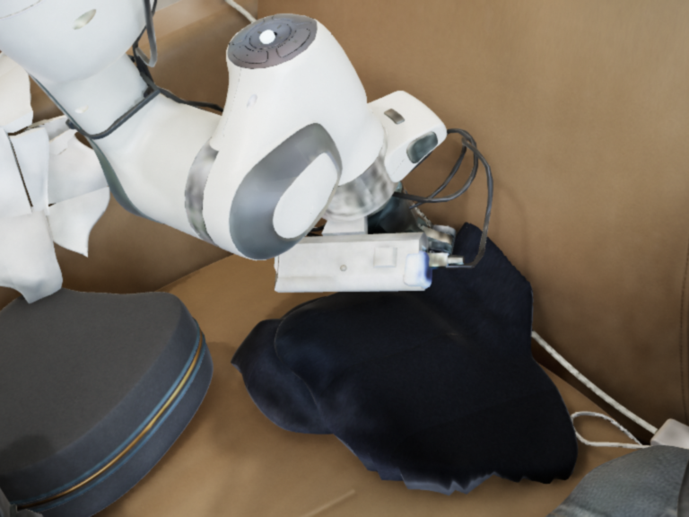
[INFO] depth at the white charging cable located at (605,417): 877 millimeters
[INFO] measured depth of pixel (291,403): 849 millimeters
[INFO] distance between pixel (483,58) and the white charging cable located at (605,417): 323 millimeters
[INFO] pixel (530,278) z distance from camera: 904 millimeters
[INFO] Euclidean pixel (113,480)–pixel (450,210): 382 millimeters
